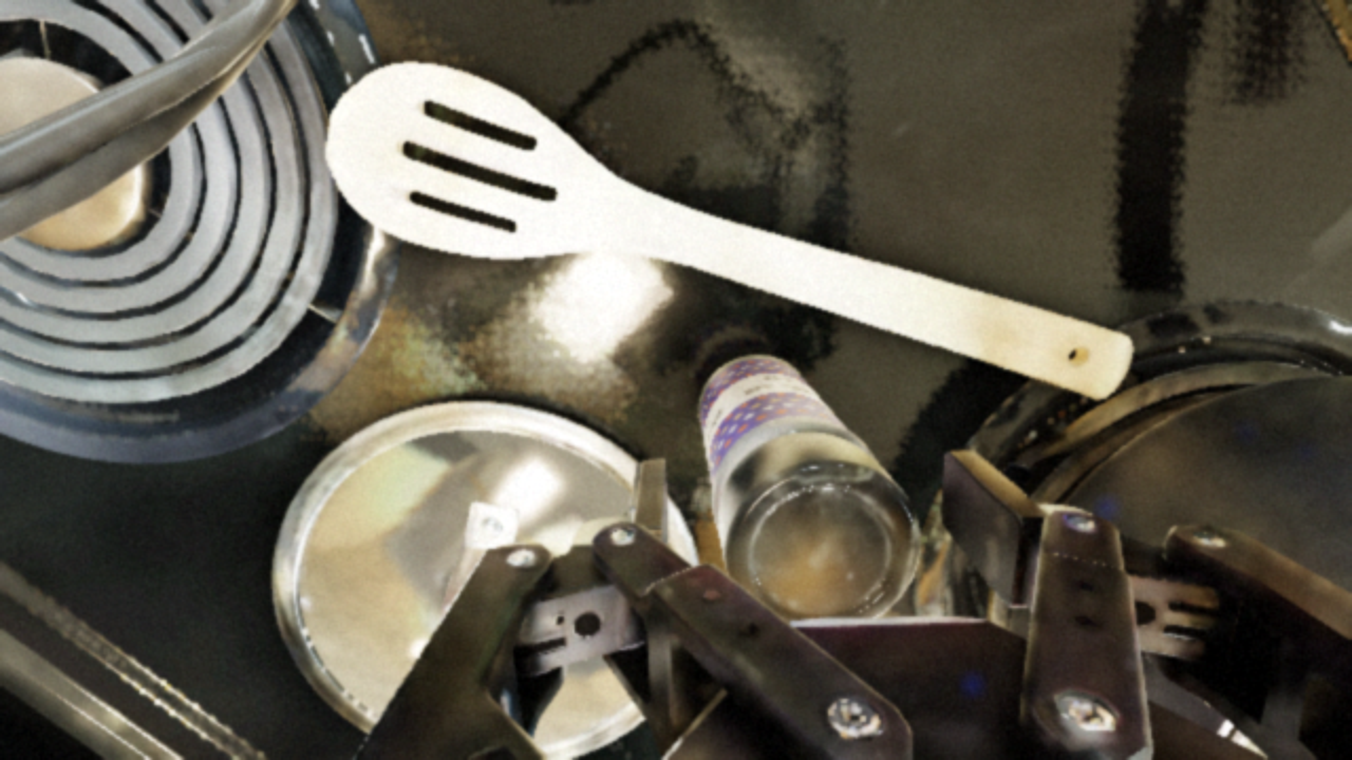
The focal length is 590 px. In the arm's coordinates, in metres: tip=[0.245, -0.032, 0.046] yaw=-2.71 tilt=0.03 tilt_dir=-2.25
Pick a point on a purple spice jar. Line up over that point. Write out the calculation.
Purple spice jar: at (759, 395)
Going straight down, the gripper lands at: (758, 402)
Error right in the picture ≈ -0.007 m
Error up in the picture ≈ 0.020 m
Picture right, in the arm's axes = (cos(yaw), sin(yaw)) = (cos(-2.71), sin(-2.71)) = (-0.908, -0.418)
Picture up, in the arm's axes = (-sin(yaw), cos(yaw)) = (0.418, -0.908)
Move = error right * picture right + error up * picture up = -0.007 * (-0.908, -0.418) + 0.020 * (0.418, -0.908) = (0.015, -0.015) m
Target = tip + move = (0.245, -0.032) + (0.015, -0.015) = (0.260, -0.047) m
Length of the move = sqrt(0.015^2 + (-0.015)^2) = 0.021 m
Lined up before the move (within 0.02 m)? 0.021 >= 0.02, so no
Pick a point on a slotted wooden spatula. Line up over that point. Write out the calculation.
Slotted wooden spatula: at (924, 300)
Going straight down, the gripper lands at: (758, 402)
Error right in the picture ≈ 0.061 m
Error up in the picture ≈ 0.040 m
Picture right, in the arm's axes = (cos(yaw), sin(yaw)) = (cos(-2.71), sin(-2.71)) = (-0.908, -0.418)
Picture up, in the arm's axes = (-sin(yaw), cos(yaw)) = (0.418, -0.908)
Move = error right * picture right + error up * picture up = 0.061 * (-0.908, -0.418) + 0.040 * (0.418, -0.908) = (-0.039, -0.062) m
Target = tip + move = (0.245, -0.032) + (-0.039, -0.062) = (0.206, -0.094) m
Length of the move = sqrt((-0.039)^2 + (-0.062)^2) = 0.073 m
Lined up before the move (within 0.02 m)? 0.073 >= 0.02, so no
